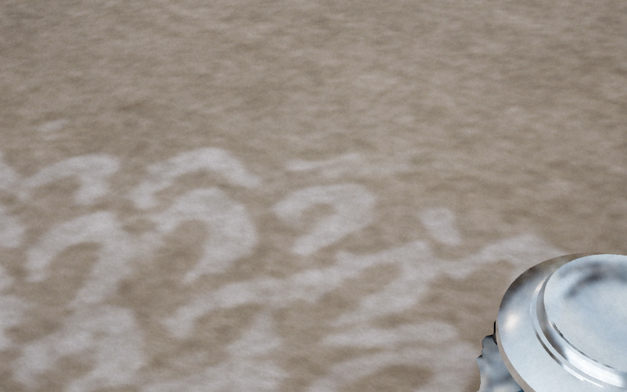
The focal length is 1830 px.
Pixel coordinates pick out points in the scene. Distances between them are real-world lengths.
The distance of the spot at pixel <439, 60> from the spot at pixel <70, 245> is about nineteen centimetres.
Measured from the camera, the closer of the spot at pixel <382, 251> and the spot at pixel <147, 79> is the spot at pixel <382, 251>.
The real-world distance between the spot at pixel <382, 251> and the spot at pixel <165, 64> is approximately seventeen centimetres.
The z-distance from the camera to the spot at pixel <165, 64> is seventy centimetres.
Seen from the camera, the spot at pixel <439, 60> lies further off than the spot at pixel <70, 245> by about twelve centimetres.
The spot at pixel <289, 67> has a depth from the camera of sixty-nine centimetres.
